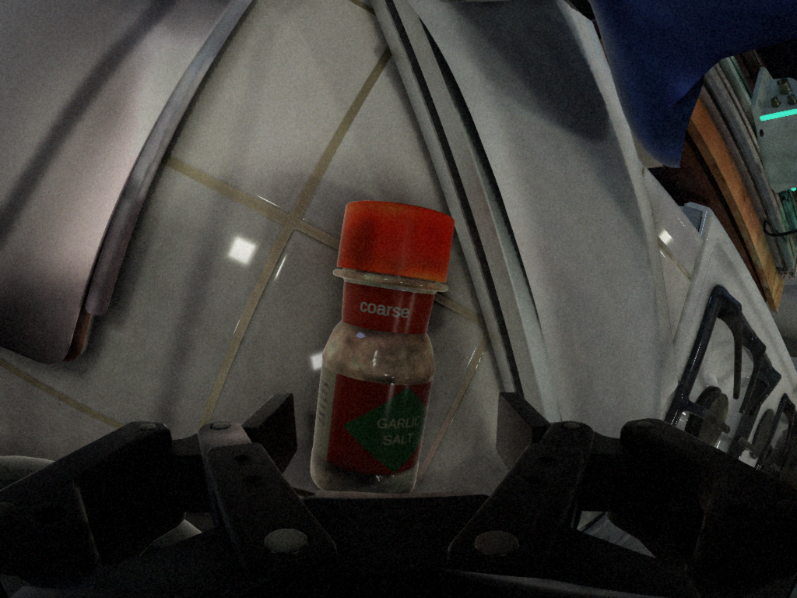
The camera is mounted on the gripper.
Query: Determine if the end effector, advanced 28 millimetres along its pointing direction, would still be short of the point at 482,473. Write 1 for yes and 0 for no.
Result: 1
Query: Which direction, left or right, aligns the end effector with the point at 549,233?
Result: right
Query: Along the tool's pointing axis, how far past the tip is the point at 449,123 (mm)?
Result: around 11 millimetres
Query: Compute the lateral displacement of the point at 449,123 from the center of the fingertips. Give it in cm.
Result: right: 2.1 centimetres
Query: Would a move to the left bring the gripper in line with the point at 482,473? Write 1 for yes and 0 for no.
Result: 0
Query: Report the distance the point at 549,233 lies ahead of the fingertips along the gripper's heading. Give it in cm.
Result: around 1.1 centimetres
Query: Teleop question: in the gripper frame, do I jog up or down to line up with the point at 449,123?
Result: up
